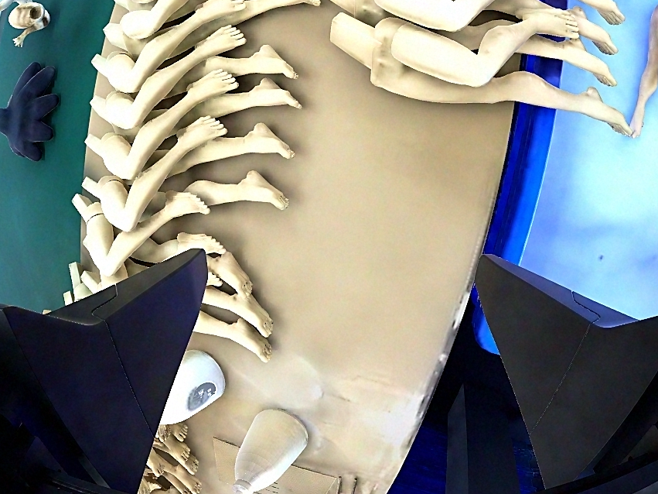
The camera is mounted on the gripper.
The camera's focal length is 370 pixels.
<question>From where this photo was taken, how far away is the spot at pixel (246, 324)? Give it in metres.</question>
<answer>0.293 m</answer>
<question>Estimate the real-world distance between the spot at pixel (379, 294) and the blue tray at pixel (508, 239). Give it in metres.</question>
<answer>0.102 m</answer>
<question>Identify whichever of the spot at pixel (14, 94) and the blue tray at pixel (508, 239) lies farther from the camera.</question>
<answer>the spot at pixel (14, 94)</answer>
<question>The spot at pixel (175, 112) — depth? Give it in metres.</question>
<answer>0.239 m</answer>
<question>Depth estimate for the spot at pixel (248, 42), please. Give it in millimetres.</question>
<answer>252 mm</answer>
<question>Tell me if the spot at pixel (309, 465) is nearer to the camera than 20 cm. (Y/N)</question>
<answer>N</answer>
